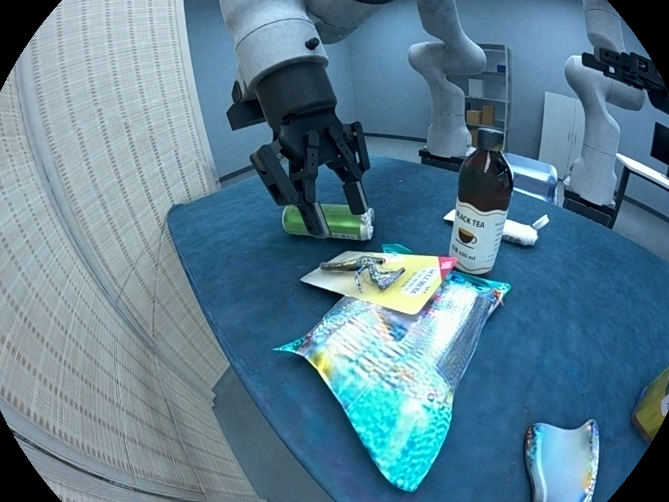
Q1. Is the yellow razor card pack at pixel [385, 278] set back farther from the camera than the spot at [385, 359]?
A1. Yes.

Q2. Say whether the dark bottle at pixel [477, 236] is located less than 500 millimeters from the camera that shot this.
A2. Yes.

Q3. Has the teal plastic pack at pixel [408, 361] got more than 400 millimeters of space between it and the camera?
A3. No.

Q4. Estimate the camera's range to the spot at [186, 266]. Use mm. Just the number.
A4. 405

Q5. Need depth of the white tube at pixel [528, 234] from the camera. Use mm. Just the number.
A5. 327

